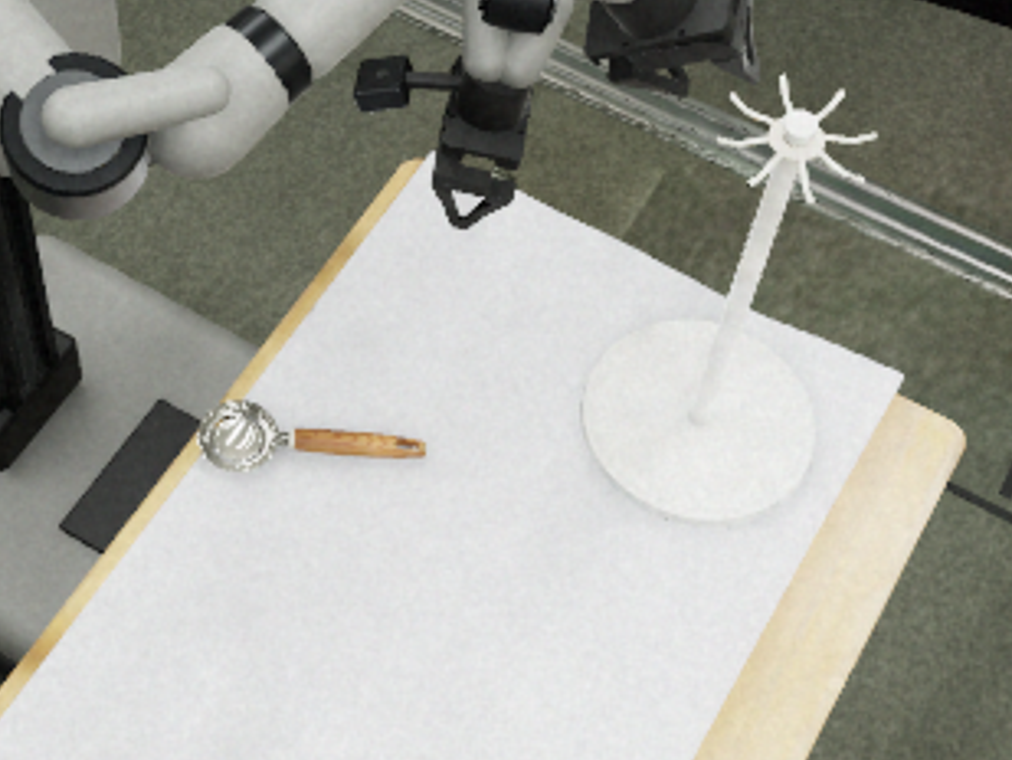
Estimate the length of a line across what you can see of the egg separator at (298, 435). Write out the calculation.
True size ≈ 16.6 cm
Opposite edges: (197, 435), (382, 435)
Apparent size = 382 - 197 = 185 px
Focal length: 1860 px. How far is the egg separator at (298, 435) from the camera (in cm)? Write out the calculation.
Depth = focal length · true size / apparent size = 1860 · 16.6 / 185 = 166.9 cm
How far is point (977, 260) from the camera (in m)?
2.520
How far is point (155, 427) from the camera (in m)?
2.147
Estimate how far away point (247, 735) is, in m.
1.535
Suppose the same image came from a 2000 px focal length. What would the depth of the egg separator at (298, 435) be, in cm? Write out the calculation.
Depth = focal length · true size / apparent size = 2000 · 16.6 / 185 = 179.5 cm
